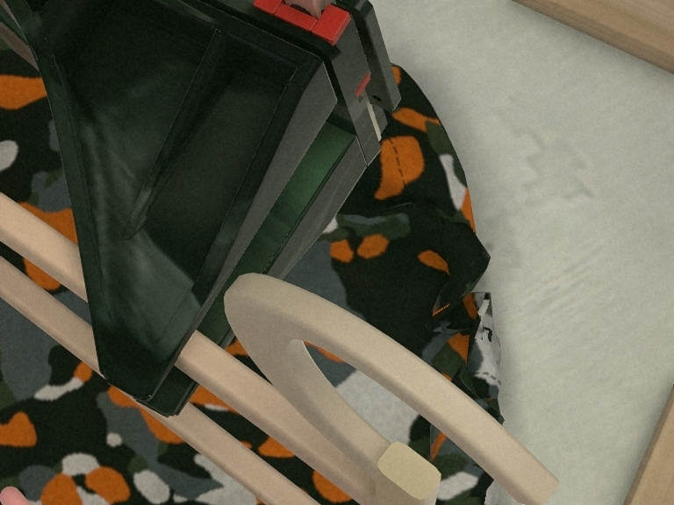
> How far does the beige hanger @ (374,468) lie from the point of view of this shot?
About 446 millimetres.
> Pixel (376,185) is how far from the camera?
It's about 781 millimetres away.
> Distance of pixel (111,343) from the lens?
About 491 millimetres from the camera.
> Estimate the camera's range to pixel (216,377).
That's 488 millimetres.
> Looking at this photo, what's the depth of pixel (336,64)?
Somewhere near 496 millimetres.
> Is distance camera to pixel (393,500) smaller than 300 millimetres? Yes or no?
no
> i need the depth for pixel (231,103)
506 millimetres from the camera.
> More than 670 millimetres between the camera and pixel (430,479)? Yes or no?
no
